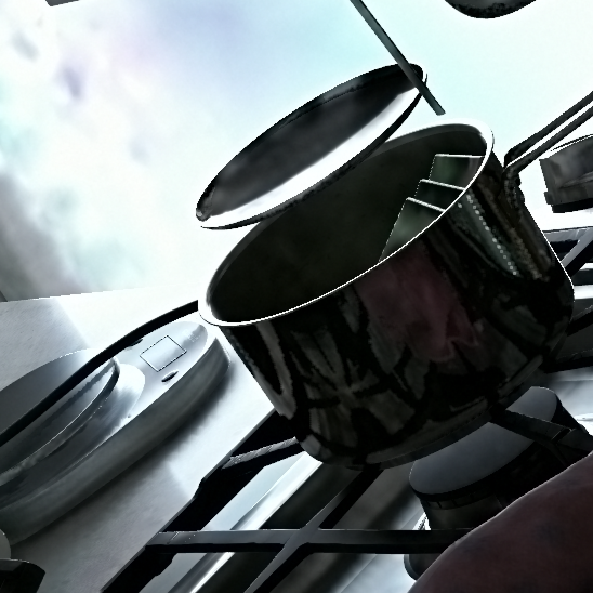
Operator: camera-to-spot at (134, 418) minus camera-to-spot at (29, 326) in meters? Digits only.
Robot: -0.35
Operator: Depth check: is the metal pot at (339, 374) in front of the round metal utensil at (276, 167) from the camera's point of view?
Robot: nope
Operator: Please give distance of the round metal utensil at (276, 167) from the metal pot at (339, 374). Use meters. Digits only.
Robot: 0.67
